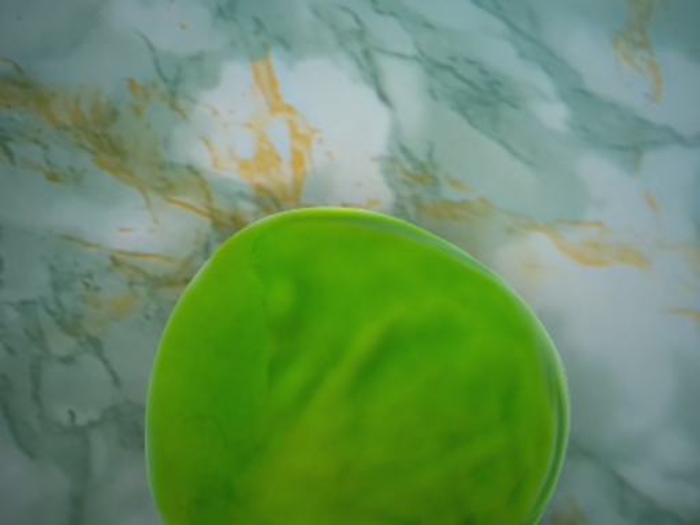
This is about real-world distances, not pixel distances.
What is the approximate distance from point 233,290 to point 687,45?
0.480 feet

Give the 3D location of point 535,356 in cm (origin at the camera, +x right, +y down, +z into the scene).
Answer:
(3.0, 1.5, 12.2)

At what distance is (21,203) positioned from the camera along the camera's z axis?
0.576ft

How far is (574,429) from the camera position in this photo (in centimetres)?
18.6

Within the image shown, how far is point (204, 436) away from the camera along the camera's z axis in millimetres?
114

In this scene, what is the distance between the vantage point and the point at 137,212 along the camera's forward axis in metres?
0.178

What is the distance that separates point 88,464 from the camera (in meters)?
0.172

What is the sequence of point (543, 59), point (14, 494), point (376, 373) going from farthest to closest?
point (543, 59) > point (14, 494) > point (376, 373)

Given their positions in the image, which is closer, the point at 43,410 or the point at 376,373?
the point at 376,373

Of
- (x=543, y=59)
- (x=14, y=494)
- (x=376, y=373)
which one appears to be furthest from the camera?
(x=543, y=59)

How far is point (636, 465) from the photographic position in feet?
0.614

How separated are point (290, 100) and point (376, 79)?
22 mm

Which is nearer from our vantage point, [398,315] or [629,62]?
[398,315]

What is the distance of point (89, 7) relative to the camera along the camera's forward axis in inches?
7.14

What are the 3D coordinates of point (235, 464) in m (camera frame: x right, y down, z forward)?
(-0.017, 0.030, 0.112)

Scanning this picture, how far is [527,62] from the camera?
0.634 ft

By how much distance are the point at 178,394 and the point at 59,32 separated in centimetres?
10.5

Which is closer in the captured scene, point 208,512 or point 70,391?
point 208,512

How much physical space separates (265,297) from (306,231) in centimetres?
1.4

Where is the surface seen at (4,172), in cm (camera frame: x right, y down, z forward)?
(-8.0, -2.1, 17.6)

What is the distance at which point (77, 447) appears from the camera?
0.564ft

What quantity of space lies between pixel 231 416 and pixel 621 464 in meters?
0.115

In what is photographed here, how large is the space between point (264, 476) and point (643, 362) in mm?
117
